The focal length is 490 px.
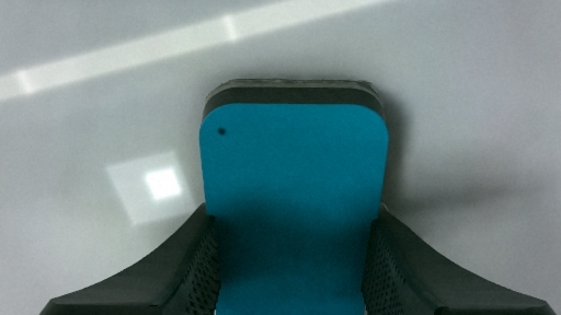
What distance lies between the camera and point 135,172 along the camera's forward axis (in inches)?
6.05

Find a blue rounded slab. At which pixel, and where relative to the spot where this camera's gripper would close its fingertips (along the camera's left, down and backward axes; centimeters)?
(263, 171), offset (0.8, -2.1, 2.5)

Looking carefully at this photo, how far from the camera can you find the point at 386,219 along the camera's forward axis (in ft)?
0.450

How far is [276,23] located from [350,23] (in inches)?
0.78

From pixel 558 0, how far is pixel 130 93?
11.9 centimetres

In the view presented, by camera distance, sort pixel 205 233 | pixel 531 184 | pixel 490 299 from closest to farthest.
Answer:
pixel 490 299 → pixel 205 233 → pixel 531 184

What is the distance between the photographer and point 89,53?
13.6 cm

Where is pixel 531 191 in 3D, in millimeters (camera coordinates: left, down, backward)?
(-80, 11, -156)

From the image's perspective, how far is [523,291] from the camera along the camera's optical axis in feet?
0.574

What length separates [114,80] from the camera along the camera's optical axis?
0.140 metres

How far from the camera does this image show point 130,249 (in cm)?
16.8

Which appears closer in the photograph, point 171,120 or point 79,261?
point 171,120

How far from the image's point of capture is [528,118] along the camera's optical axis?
144 mm

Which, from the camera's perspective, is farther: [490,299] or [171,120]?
[171,120]

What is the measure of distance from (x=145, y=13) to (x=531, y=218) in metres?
0.135

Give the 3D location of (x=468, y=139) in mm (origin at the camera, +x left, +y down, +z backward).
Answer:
(-56, -5, -147)

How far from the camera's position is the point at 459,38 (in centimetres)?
13.3

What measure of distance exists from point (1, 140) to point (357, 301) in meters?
0.120
